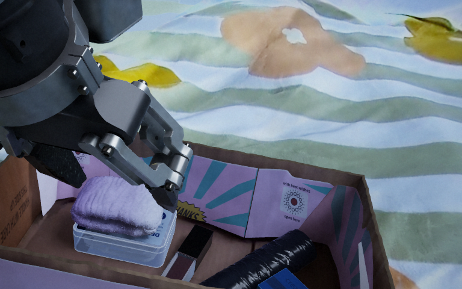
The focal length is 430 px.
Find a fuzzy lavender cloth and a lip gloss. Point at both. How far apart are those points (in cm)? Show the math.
Fuzzy lavender cloth: at (100, 197), depth: about 39.0 cm
Lip gloss: at (190, 261), depth: about 39.2 cm
Difference across the image: about 10.0 cm
Depth difference = 39.2 - 39.0 = 0.2 cm
Distance = sqrt(difference across the image^2 + depth difference^2) = sqrt(10.0^2 + 0.2^2) = 10.0 cm
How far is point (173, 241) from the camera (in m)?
0.436
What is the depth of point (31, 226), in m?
0.425
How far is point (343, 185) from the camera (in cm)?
42.6
